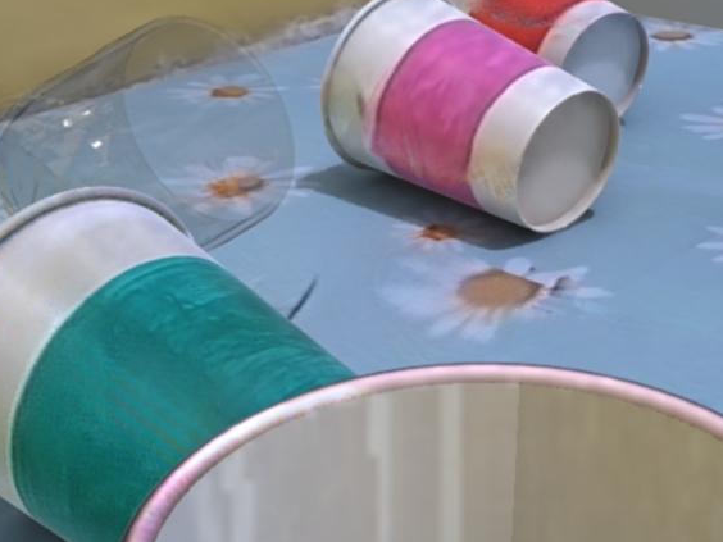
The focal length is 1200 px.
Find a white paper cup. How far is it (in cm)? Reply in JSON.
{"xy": [485, 124], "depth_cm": 40.7}
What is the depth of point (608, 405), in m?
0.150
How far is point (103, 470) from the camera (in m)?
0.222
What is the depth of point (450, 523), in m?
0.162
